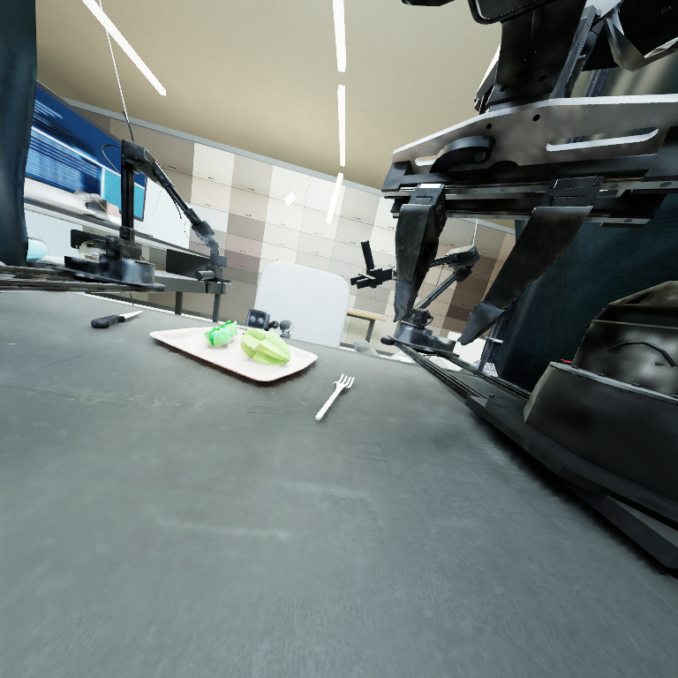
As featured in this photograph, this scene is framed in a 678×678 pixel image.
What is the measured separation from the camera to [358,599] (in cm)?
8.5

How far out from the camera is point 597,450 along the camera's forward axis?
0.175 meters

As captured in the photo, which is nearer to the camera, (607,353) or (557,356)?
(607,353)

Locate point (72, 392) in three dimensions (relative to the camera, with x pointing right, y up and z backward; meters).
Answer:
(-0.215, -0.043, -0.161)

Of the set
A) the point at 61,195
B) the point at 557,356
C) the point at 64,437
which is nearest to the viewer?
the point at 64,437

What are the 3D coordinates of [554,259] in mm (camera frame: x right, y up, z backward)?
(107, 40, -99)

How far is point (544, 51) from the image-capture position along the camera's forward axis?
9.3cm

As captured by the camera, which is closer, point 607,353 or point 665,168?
point 665,168

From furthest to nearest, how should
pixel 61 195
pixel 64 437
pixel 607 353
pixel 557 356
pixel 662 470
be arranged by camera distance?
pixel 61 195 > pixel 557 356 > pixel 607 353 > pixel 662 470 > pixel 64 437

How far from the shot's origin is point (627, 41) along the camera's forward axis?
96mm

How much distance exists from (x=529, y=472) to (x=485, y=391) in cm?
26.5

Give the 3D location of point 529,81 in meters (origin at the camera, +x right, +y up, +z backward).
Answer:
(0.095, 0.129, -0.100)

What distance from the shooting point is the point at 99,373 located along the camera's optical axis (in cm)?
19.1

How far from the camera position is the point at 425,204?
137 millimetres

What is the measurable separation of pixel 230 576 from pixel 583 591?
0.180 m

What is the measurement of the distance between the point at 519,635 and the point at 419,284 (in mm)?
187

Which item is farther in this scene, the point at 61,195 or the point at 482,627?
the point at 61,195

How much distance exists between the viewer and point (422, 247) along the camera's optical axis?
13.9 centimetres

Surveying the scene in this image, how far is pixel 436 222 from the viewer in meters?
0.150

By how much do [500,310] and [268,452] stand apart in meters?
0.180

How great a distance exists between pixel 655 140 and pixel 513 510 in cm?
22.5

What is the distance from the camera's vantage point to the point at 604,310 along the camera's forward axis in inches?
9.08

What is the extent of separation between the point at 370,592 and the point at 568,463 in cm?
20.0
